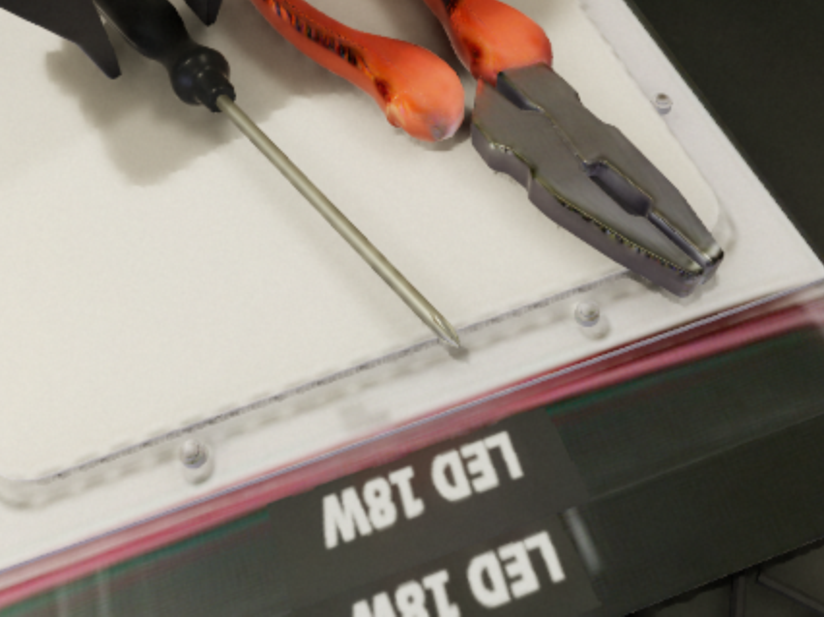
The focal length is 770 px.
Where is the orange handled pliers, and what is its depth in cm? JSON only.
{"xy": [604, 194], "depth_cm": 18.1}
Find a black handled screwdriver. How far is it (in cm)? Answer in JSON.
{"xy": [120, 10], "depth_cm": 22.1}
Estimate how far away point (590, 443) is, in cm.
16.9
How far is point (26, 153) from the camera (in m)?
0.215
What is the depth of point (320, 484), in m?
0.168
